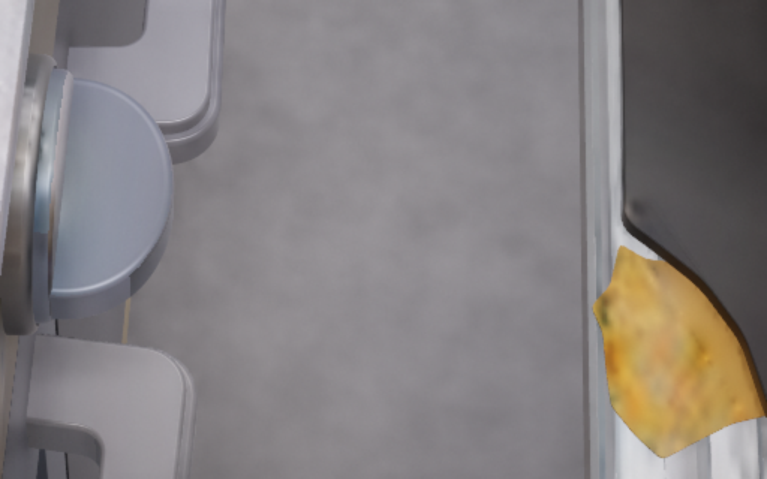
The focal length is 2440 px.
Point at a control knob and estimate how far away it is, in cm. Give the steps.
Pixel: (119, 160)
Endpoints: (98, 314), (111, 85)
Apparent span = √((111 - 98)² + (314 - 85)²) = 229 px
Physical span ≈ 4.6 cm
Depth = focal length · physical span / apparent span = 2440 · 4.6 / 229 = 49.0 cm
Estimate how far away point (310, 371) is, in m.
1.072
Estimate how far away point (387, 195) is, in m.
1.119
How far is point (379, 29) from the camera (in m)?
1.163
